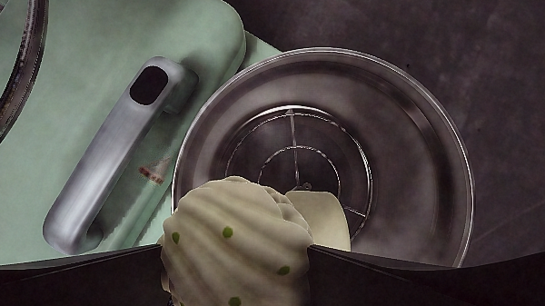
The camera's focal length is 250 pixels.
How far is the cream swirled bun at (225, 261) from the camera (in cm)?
7.7
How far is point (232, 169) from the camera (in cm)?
21.4
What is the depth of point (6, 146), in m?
0.178
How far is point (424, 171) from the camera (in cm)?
15.5
